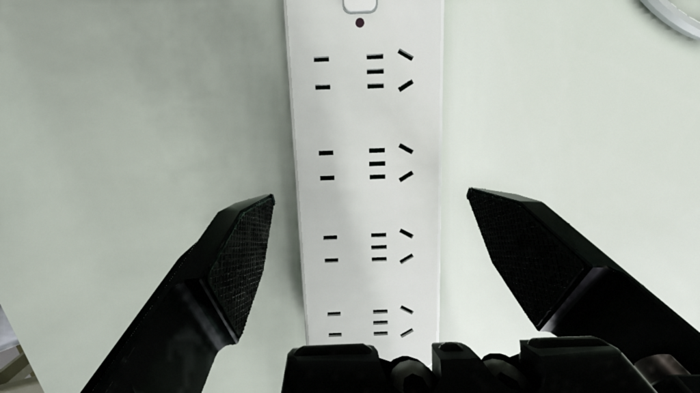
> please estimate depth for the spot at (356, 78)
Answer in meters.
0.104 meters
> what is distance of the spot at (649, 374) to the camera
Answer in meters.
0.039 meters
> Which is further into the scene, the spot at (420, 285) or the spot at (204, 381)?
the spot at (420, 285)
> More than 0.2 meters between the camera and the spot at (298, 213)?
no
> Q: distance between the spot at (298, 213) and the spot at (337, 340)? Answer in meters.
0.068 meters
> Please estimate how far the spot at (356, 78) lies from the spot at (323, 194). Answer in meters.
0.053 meters
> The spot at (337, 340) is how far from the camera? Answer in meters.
0.121 meters
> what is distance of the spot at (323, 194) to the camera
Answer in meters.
0.110 meters
